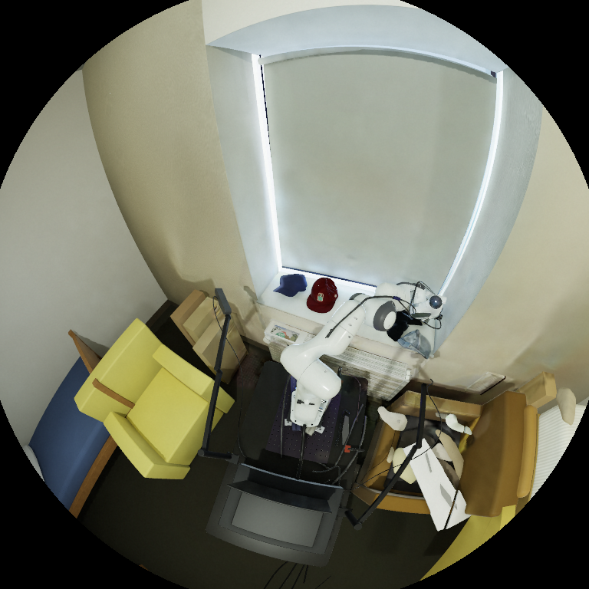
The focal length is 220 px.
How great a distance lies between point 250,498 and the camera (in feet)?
1.993

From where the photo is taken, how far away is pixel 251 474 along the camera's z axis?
706 millimetres

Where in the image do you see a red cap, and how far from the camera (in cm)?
(327, 286), 145.6 cm

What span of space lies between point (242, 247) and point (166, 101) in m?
0.981

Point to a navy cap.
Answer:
[290, 287]

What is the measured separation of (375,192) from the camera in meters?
1.021

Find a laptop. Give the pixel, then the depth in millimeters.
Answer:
[268,510], 569 millimeters

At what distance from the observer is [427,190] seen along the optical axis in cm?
87.8

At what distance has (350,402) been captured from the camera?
3.298 feet

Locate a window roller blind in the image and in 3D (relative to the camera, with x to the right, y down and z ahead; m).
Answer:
(381, 130), at (0.421, -0.793, 0.773)

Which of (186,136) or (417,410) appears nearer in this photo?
(186,136)

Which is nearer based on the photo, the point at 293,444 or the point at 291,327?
the point at 293,444

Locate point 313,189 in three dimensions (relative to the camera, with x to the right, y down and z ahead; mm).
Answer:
(110, -615, 1162)

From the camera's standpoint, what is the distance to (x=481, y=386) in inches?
40.94

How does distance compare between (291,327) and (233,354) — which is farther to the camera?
(233,354)

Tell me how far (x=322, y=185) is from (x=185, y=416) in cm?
183.0

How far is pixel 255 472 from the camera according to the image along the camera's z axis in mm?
712

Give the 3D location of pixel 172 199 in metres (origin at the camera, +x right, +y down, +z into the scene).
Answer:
(-0.796, -0.621, 1.163)

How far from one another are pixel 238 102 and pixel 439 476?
2147mm

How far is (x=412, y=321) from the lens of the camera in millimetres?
1253

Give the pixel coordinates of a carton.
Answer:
(201, 318)

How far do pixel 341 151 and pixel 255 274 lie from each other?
0.919m
